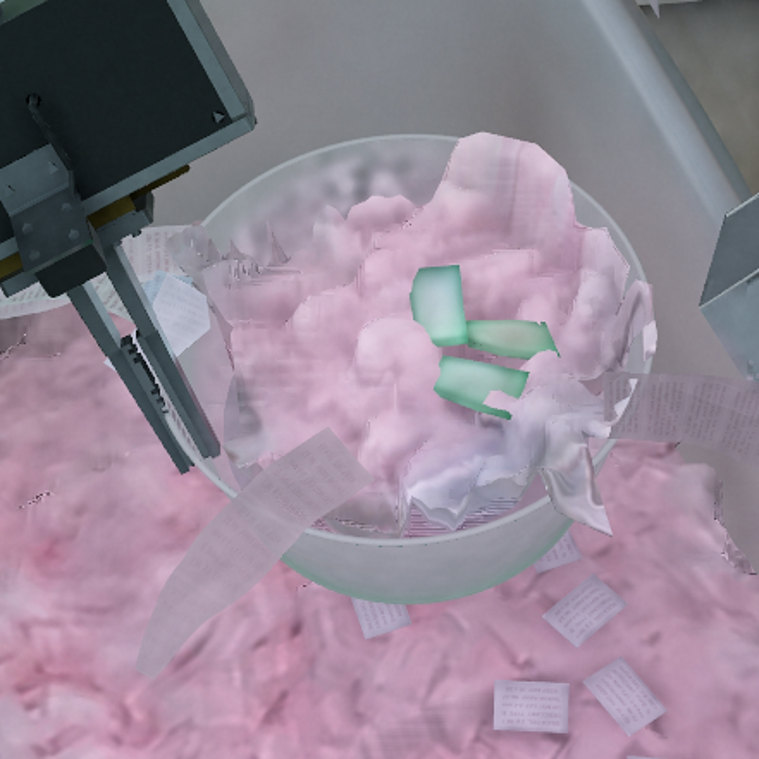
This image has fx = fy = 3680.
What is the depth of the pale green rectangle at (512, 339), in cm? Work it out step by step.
True size ≈ 3.2 cm
Endpoints: (468, 339), (552, 339)
Size in pixels = 552 - 468 = 84 px
Distance = focal length * true size / size in pixels = 3680 * 3.2 / 84 = 140.2 cm
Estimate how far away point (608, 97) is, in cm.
158.1
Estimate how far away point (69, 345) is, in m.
1.66
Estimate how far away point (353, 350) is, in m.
1.39
